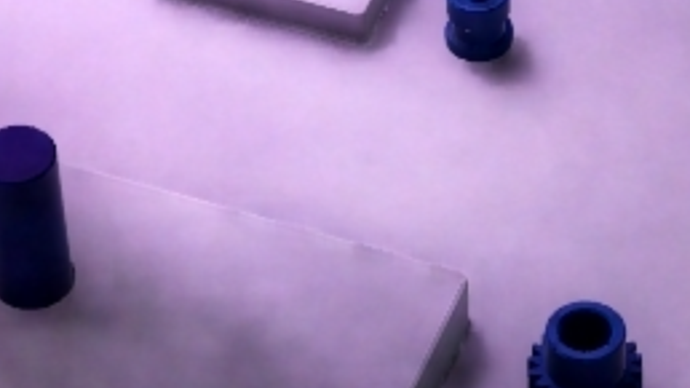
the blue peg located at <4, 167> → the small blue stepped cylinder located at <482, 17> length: 12 cm
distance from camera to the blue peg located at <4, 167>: 78 cm
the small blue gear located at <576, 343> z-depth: 80 cm
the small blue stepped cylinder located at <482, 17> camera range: 85 cm
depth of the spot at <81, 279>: 81 cm
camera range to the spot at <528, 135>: 85 cm
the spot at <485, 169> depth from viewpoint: 84 cm
